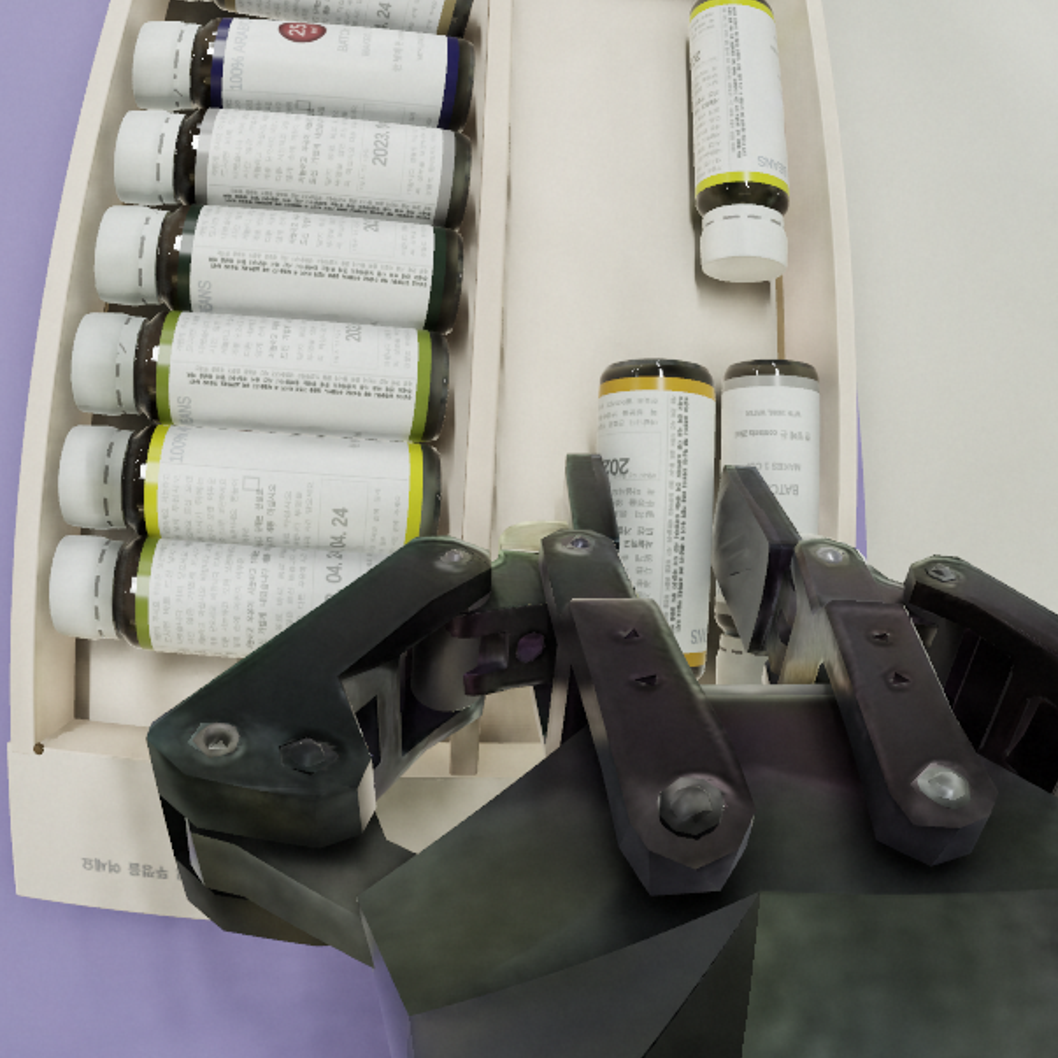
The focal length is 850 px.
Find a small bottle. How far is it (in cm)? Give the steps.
Position in the image: (306, 502)
Endpoints: (122, 479), (440, 502)
Size in pixels = √((440 − 122)² + (502 − 479)²) = 319 px
True size ≈ 6.3 cm
Distance from the camera = focal length × true size ÷ size in pixels = 850 × 6.3 ÷ 319 = 16.8 cm
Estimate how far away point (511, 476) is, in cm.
19.8
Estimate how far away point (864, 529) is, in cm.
21.4
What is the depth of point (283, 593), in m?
0.16
